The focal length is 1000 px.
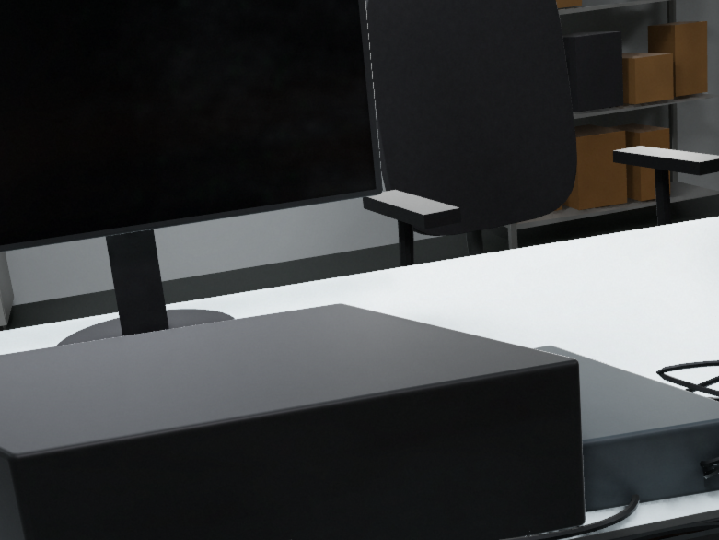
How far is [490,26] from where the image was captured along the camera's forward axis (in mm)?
2115

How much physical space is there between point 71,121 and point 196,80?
0.129m

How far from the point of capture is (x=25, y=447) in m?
0.551

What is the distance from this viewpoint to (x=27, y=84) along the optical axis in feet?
3.131

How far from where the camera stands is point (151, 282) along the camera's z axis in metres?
1.061

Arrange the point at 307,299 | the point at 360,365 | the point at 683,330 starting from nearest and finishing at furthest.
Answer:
the point at 360,365
the point at 683,330
the point at 307,299

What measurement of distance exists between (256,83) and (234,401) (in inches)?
19.73

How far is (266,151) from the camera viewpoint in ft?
3.380

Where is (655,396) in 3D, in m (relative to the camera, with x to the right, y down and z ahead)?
(0.201, 0.086, 0.685)

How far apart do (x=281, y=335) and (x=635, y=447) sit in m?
0.248

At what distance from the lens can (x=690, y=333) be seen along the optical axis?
37.32 inches

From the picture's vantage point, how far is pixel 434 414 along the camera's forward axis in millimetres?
587

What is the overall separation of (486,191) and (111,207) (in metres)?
1.244

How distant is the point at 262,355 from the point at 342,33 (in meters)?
0.469

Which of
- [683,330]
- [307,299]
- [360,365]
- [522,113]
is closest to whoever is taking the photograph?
[360,365]

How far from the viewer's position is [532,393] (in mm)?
597

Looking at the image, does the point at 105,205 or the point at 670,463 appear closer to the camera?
the point at 670,463

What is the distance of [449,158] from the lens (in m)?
2.092

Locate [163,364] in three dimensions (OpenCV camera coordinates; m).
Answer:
(-0.132, 0.063, 0.667)

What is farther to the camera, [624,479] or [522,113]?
[522,113]

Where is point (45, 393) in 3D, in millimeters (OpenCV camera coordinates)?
(-201, 79, 633)

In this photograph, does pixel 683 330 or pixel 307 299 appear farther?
pixel 307 299

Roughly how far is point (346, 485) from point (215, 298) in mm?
676
